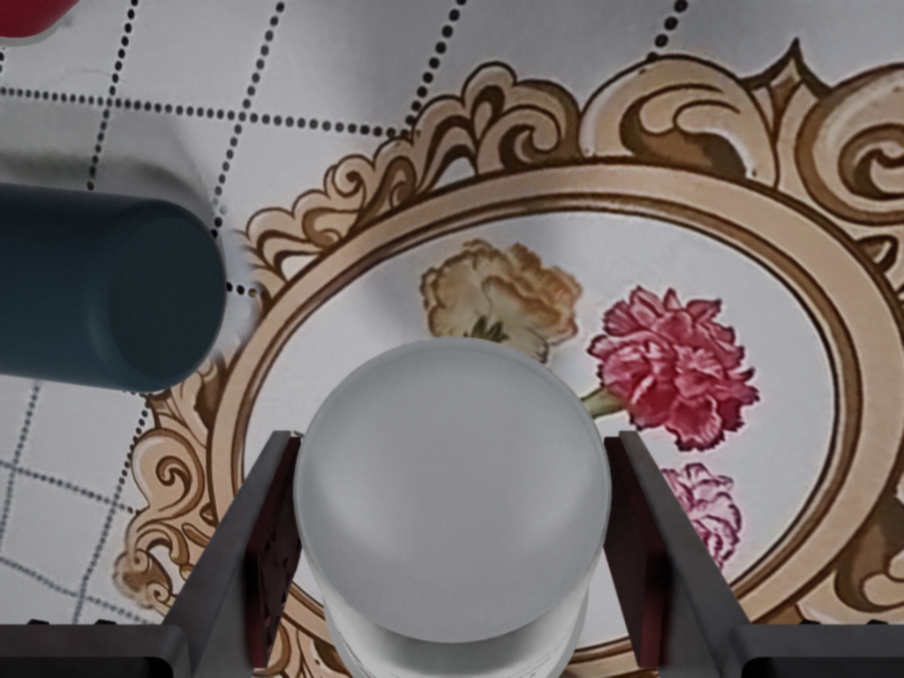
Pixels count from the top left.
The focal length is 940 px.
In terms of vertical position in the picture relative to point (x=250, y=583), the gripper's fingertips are further up.
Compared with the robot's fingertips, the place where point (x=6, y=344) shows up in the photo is higher.
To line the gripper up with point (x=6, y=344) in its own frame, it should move 14.6 centimeters left and 1.3 centimeters down.
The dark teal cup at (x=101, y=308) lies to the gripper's left.
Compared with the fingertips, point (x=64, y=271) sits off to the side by 12.0 centimeters left.
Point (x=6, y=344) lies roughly 19.3 centimeters from the fingertips.
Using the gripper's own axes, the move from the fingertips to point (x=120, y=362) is 10.5 centimeters left, 1.5 centimeters down and 11.4 centimeters forward.
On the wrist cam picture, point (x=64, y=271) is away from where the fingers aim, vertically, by 1.4 centimeters up.
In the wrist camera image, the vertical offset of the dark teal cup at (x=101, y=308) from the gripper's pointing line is 0.3 centimeters up.
